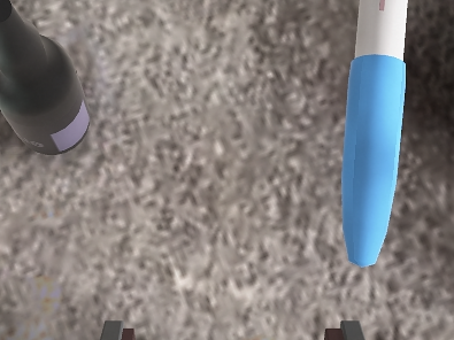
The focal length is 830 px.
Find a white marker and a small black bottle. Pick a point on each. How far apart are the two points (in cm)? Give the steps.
White marker: at (378, 21), depth ≈ 19.2 cm
Small black bottle: at (45, 98), depth ≈ 22.9 cm
Offset across the image ≈ 8.6 cm
Depth offset = 22.9 − 19.2 = 3.7 cm
Distance = √(offset across the image² + depth offset²) = √(8.6² + 3.7²) = 9.4 cm
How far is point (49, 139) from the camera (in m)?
0.257
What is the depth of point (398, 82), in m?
0.190
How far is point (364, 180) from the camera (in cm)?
18.4
